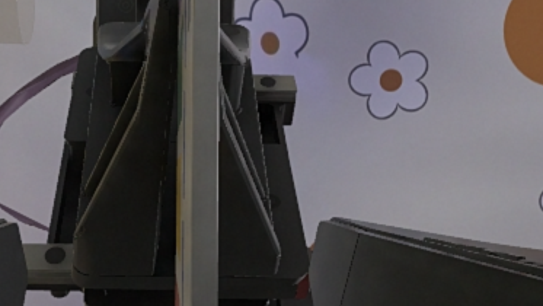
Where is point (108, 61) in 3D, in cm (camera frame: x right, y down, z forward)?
(-4.9, -2.7, 19.9)

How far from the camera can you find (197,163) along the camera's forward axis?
0.076 metres

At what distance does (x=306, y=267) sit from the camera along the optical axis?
0.182 meters

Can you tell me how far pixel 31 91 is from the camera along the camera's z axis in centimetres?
29.8

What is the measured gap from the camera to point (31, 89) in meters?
0.298

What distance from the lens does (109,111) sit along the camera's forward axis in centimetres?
20.9

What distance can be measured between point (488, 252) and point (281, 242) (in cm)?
13.6

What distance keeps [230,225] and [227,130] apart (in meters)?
0.029

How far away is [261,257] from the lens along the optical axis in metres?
0.170

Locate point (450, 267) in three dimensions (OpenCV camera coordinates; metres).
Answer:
(0.013, 0.009, 0.056)

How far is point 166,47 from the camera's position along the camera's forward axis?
0.126 metres

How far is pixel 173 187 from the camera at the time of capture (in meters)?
0.197

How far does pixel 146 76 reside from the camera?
131mm

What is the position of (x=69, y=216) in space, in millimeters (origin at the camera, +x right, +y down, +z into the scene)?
(-63, 20, 208)
